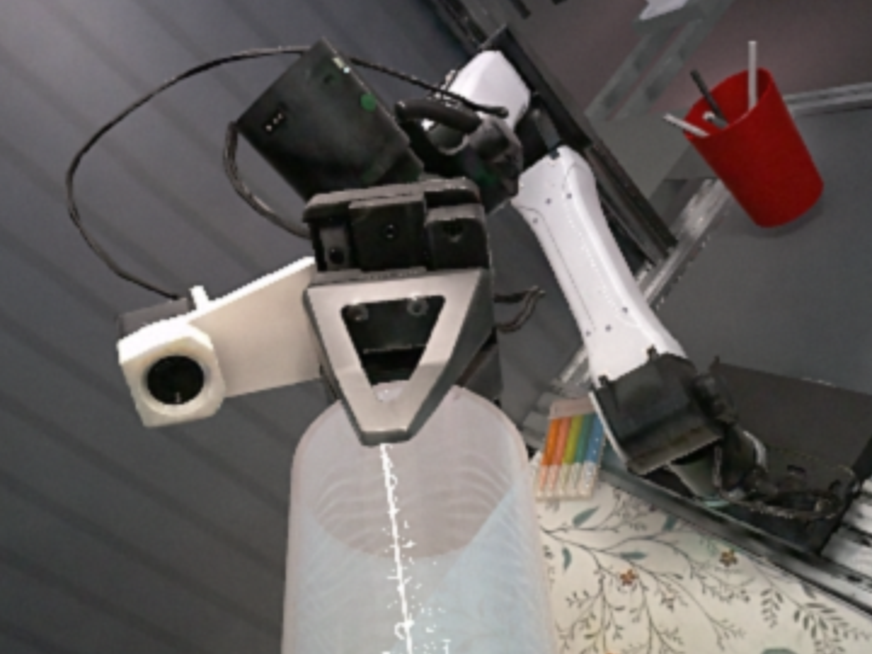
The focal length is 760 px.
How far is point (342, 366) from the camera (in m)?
0.246
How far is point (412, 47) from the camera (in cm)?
75.8
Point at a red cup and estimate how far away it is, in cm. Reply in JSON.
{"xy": [771, 151], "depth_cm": 76.1}
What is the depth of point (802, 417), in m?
0.622
